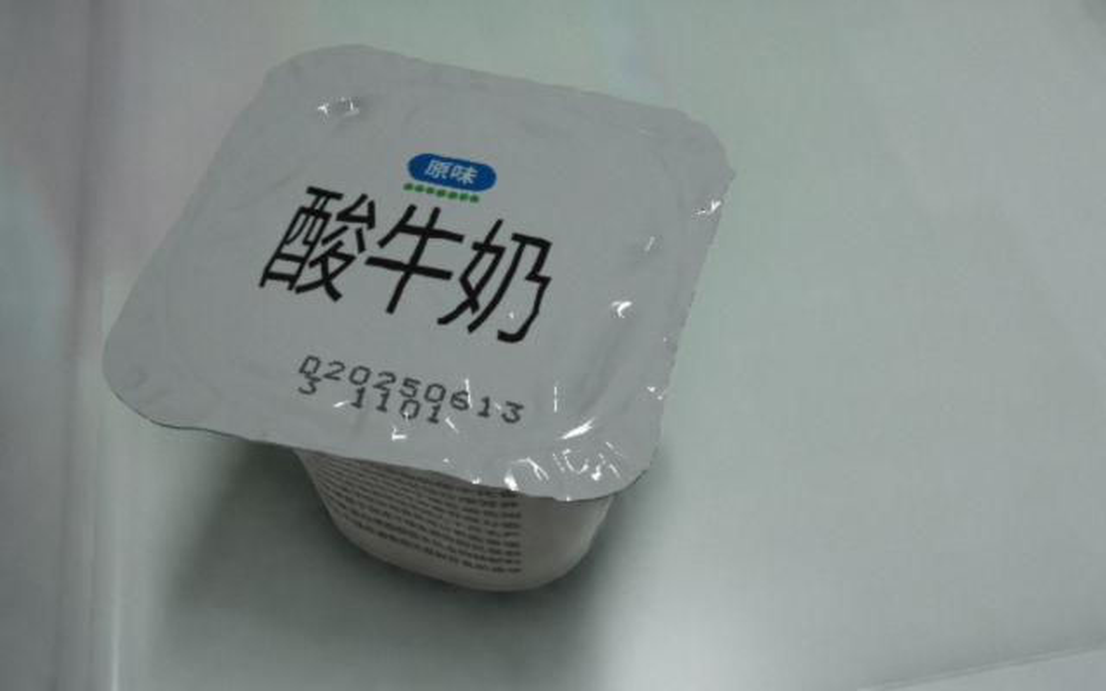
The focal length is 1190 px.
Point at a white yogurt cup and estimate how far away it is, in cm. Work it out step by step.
Pixel: (481, 313)
Endpoints: (167, 232), (669, 376)
Size in pixels = sqrt((669 - 167)^2 + (376 - 232)^2) = 522 px
Physical size: about 6.7 cm
Distance from the camera = focal length * physical size / size in pixels = 1190 * 6.7 / 522 = 15.3 cm
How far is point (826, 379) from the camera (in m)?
0.209
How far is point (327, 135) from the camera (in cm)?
16.2
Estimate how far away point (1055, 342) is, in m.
0.212
